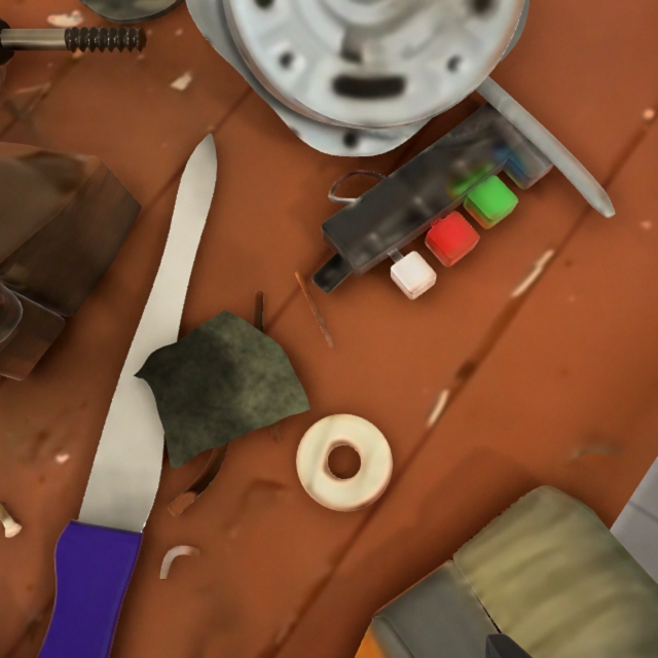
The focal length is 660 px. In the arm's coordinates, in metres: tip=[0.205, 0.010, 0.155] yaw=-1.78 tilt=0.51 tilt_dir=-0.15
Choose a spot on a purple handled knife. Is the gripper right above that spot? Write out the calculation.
Purple handled knife: at (89, 559)
Going straight down, the gripper lands at: (352, 580)
Error right in the image ≈ -0.078 m
Error up in the image ≈ 0.011 m
Image right, in the arm's axes = (cos(yaw), sin(yaw)) = (cos(-1.78), sin(-1.78)) = (-0.208, -0.978)
Image up, in the arm's axes = (-sin(yaw), cos(yaw)) = (0.978, -0.208)
Move = error right × image right + error up × image up = -0.078 × (-0.208, -0.978) + 0.011 × (0.978, -0.208) = (0.027, 0.074) m
New position = tip + move = (0.205, 0.010) + (0.027, 0.074) = (0.232, 0.084) m
Length of the move = √(0.027² + 0.074²) = 0.079 m
Lined up (within 0.02 m)? 0.079 ≥ 0.02, so no
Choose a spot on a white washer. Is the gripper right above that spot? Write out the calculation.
White washer: at (312, 453)
Going straight down, the gripper lands at: (352, 580)
Error right in the image ≈ -0.011 m
Error up in the image ≈ 0.039 m
Image right, in the arm's axes = (cos(yaw), sin(yaw)) = (cos(-1.78), sin(-1.78)) = (-0.208, -0.978)
Image up, in the arm's axes = (-sin(yaw), cos(yaw)) = (0.978, -0.208)
Move = error right × image right + error up × image up = -0.011 × (-0.208, -0.978) + 0.039 × (0.978, -0.208) = (0.040, 0.003) m
New position = tip + move = (0.205, 0.010) + (0.040, 0.003) = (0.245, 0.013) m
Length of the move = √(0.040² + 0.003²) = 0.040 m
Lined up (within 0.02 m)? 0.040 ≥ 0.02, so no
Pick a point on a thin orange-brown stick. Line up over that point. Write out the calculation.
Thin orange-brown stick: at (317, 315)
Going straight down, the gripper lands at: (352, 580)
Error right in the image ≈ -0.008 m
Error up in the image ≈ 0.084 m
Image right, in the arm's axes = (cos(yaw), sin(yaw)) = (cos(-1.78), sin(-1.78)) = (-0.208, -0.978)
Image up, in the arm's axes = (-sin(yaw), cos(yaw)) = (0.978, -0.208)
Move = error right × image right + error up × image up = -0.008 × (-0.208, -0.978) + 0.084 × (0.978, -0.208) = (0.084, -0.010) m
New position = tip + move = (0.205, 0.010) + (0.084, -0.010) = (0.289, 0.000) m
Length of the move = √(0.084² + (-0.010)²) = 0.085 m
Lined up to begin with (within 0.02 m)? 0.085 ≥ 0.02, so no
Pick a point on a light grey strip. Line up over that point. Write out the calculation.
Light grey strip: at (559, 152)
Going straight down, the gripper lands at: (352, 580)
Error right in the image ≈ 0.072 m
Error up in the image ≈ 0.128 m
Image right, in the arm's axes = (cos(yaw), sin(yaw)) = (cos(-1.78), sin(-1.78)) = (-0.208, -0.978)
Image up, in the arm's axes = (-sin(yaw), cos(yaw)) = (0.978, -0.208)
Move = error right × image right + error up × image up = 0.072 × (-0.208, -0.978) + 0.128 × (0.978, -0.208) = (0.110, -0.097) m
New position = tip + move = (0.205, 0.010) + (0.110, -0.097) = (0.315, -0.087) m
Length of the move = √(0.110² + (-0.097)²) = 0.147 m
Lined up to begin with (within 0.02 m)? 0.147 ≥ 0.02, so no
